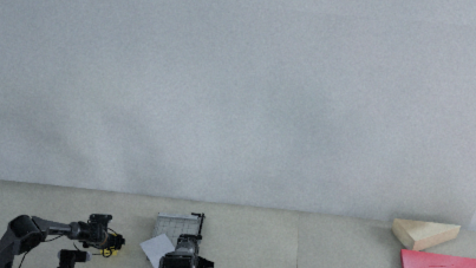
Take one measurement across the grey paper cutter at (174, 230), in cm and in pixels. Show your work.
Actual size ≈ 17.9 cm
Edge pixels: (153, 230), (199, 230)
Apparent size = 199 - 153 = 46 px
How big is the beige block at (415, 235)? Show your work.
Actual size ≈ 23.2 cm
Edge pixels: (393, 233), (450, 239)
Apparent size = √((450 - 393)² + (239 - 233)²) = 57 px
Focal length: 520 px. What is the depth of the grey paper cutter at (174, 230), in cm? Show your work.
Distance = focal length × actual size / apparent size = 520 × 17.9 / 46 = 202.3 cm
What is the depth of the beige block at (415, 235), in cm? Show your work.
Distance = focal length × actual size / apparent size = 520 × 23.2 / 57 = 211.6 cm
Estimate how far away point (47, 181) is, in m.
2.295
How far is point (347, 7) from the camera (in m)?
1.683
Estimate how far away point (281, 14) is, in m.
1.724
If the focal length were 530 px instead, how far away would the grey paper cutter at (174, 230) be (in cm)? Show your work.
Distance = focal length × actual size / apparent size = 530 × 17.9 / 46 = 206.2 cm
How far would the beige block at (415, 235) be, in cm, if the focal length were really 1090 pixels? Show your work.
Distance = focal length × actual size / apparent size = 1090 × 23.2 / 57 = 443.6 cm
